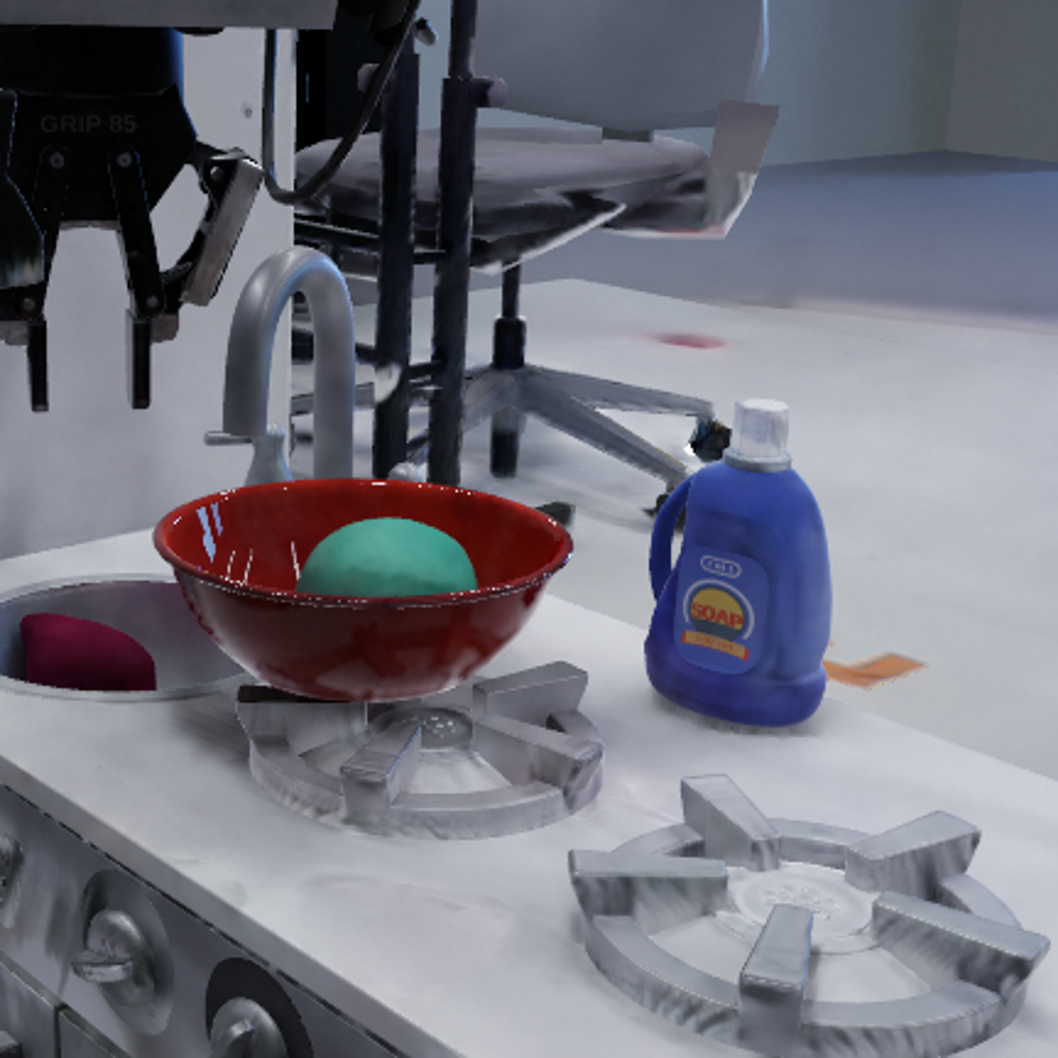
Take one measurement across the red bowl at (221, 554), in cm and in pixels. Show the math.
Physical size ≈ 13.2 cm
Edges: (179, 590), (546, 590)
Size in pixels = 546 - 179 = 367 px
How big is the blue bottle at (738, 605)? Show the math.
Physical size ≈ 9.8 cm
Edges: (733, 722), (746, 470)
Size in pixels = √((746 - 733)² + (722 - 470)²) = 252 px
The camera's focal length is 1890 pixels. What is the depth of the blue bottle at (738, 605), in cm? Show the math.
Depth = focal length · physical size / size in pixels = 1890 · 9.8 / 252 = 73.5 cm
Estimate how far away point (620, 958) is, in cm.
54.7
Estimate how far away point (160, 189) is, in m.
0.728
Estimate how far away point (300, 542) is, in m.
0.780
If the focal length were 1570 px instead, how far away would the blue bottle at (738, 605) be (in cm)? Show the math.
Depth = focal length · physical size / size in pixels = 1570 · 9.8 / 252 = 61.1 cm
